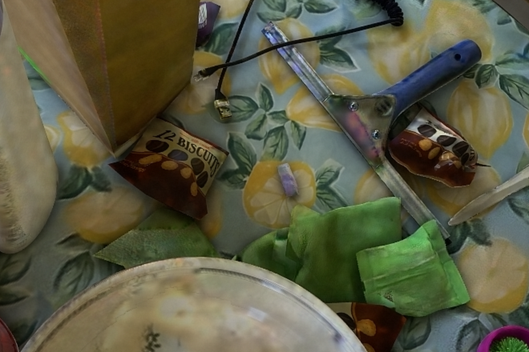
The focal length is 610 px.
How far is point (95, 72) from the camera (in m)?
0.494
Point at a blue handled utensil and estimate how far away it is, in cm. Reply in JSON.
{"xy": [369, 120], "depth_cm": 62.5}
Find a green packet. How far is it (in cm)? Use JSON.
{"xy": [419, 259], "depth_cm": 58.3}
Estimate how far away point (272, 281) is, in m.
0.526
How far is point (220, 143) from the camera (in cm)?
63.3
